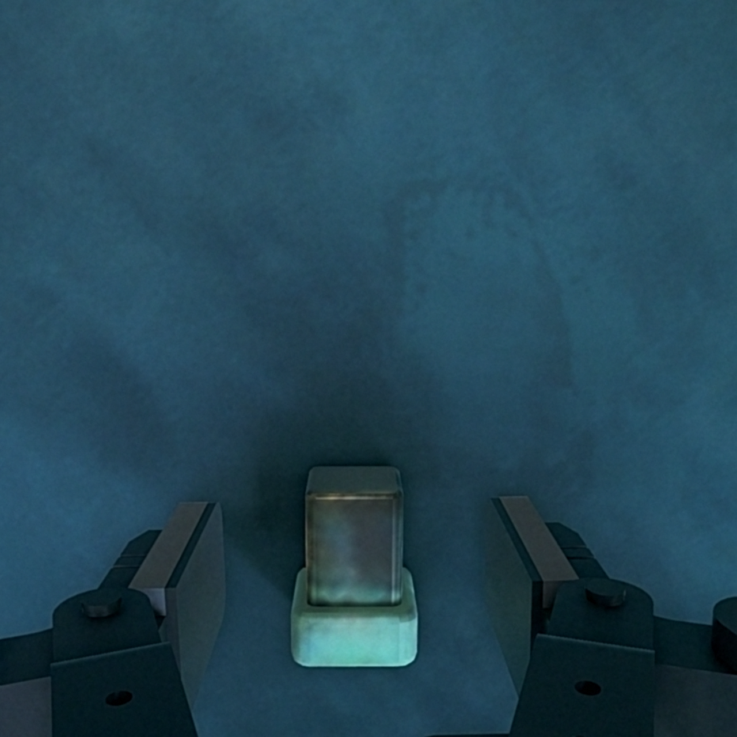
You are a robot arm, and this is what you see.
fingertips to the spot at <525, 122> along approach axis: 1.0 in.
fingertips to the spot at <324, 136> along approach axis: 1.0 in.
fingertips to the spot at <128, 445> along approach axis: 1.0 in.
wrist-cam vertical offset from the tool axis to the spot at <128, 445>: 0.5 in up.
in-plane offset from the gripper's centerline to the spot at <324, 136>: 0.2 in to the left and 2.9 in up.
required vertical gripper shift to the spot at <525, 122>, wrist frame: 3.0 in up.
